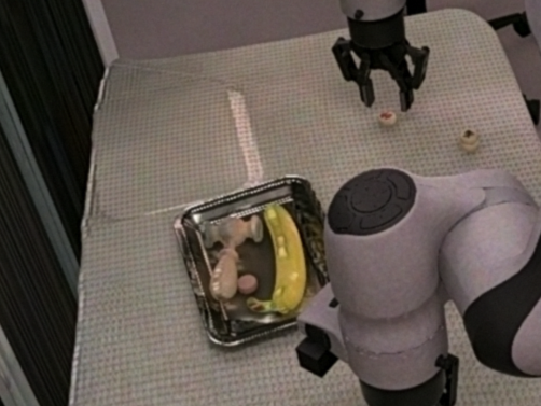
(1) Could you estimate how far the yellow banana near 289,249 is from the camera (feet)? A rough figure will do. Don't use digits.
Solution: Four feet
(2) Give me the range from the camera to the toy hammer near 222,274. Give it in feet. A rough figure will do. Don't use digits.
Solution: Four feet
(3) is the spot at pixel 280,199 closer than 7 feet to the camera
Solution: Yes
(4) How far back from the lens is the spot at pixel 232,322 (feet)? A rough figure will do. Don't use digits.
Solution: Four feet
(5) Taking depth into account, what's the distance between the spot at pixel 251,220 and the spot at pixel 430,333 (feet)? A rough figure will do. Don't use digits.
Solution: Two feet
